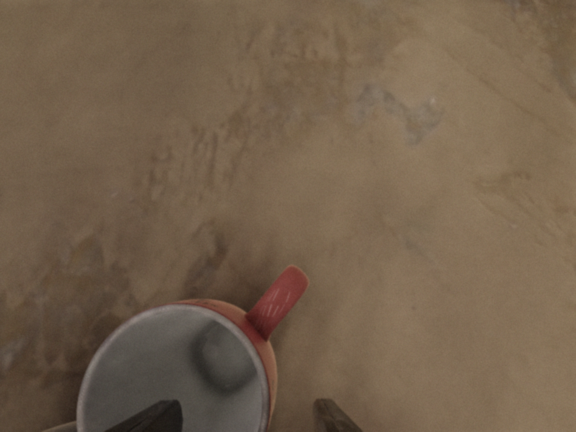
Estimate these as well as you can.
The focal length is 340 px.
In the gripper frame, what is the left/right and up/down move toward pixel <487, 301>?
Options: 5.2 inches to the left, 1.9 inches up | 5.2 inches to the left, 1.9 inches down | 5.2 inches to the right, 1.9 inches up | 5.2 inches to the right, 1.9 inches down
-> 5.2 inches to the right, 1.9 inches down
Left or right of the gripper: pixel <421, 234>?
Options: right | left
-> right
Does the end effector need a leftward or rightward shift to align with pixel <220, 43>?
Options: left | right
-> left
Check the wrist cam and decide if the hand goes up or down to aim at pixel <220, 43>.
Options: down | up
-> up
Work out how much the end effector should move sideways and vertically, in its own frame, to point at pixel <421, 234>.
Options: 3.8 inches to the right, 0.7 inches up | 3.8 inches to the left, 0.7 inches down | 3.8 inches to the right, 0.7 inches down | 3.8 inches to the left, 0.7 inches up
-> 3.8 inches to the right, 0.7 inches down
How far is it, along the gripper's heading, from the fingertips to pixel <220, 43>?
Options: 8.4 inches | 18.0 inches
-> 8.4 inches
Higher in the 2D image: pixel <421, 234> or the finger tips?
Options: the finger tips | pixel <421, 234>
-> pixel <421, 234>
